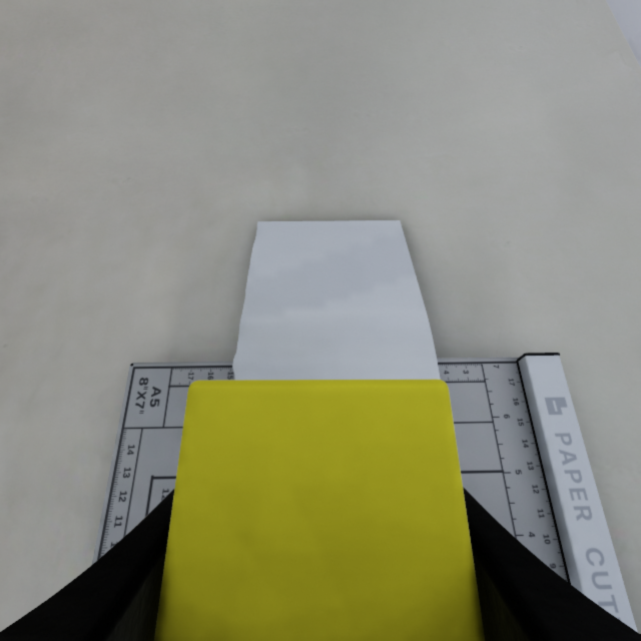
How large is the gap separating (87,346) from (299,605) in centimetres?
23.2

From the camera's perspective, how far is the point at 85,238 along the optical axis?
11.12 inches

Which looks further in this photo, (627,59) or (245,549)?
(627,59)

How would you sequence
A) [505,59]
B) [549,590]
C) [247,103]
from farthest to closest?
[505,59] → [247,103] → [549,590]

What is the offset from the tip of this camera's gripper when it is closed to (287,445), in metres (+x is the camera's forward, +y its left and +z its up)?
(-0.025, 0.007, 0.025)

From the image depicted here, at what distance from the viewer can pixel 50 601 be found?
0.211 ft

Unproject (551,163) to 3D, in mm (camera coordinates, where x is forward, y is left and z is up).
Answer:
(316, -188, 128)

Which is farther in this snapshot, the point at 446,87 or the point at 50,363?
the point at 446,87

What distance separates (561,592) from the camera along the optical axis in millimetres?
66

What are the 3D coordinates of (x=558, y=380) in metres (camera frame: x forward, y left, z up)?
(0.190, -0.117, -0.029)

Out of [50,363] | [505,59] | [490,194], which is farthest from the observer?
[505,59]

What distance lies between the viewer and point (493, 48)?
37.7 centimetres

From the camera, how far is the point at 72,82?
1.156 ft

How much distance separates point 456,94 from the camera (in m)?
0.35

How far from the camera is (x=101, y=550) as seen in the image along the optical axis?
0.549 feet

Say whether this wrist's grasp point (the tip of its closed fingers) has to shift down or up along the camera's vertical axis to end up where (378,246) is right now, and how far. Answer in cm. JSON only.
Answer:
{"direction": "up", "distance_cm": 10.1}

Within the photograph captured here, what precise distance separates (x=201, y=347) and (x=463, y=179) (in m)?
0.24

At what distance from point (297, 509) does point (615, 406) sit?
0.794 ft

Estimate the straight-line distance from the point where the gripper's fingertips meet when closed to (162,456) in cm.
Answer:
10.6

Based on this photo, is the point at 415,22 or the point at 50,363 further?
the point at 415,22

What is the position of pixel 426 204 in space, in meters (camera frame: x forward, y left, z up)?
(0.298, -0.081, 0.089)

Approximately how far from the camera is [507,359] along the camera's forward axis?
8.05 inches

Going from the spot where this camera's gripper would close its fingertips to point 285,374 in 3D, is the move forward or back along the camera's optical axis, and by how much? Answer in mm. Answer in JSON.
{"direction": "forward", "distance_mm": 89}

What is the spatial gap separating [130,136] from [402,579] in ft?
1.20

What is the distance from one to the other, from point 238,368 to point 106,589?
13.4cm

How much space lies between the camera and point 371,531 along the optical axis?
0.252 feet

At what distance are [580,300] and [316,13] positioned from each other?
1.235 ft
